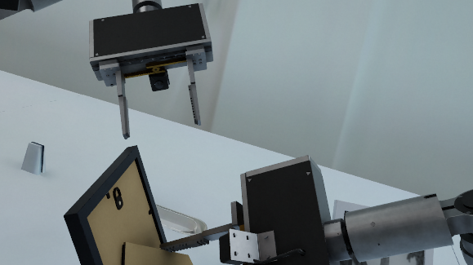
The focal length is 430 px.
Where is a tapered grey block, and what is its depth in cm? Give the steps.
Position in the image: (35, 166)
Edges: (32, 173), (40, 144)
Apparent span = sqrt((40 - 32)^2 + (173 - 144)^2) = 30 px
Real span: about 6.4 cm
Distance = focal length * real span / apparent span = 430 * 6.4 / 30 = 91.7 cm
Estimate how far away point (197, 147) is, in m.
1.280
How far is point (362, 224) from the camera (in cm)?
37.4
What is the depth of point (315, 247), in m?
0.381
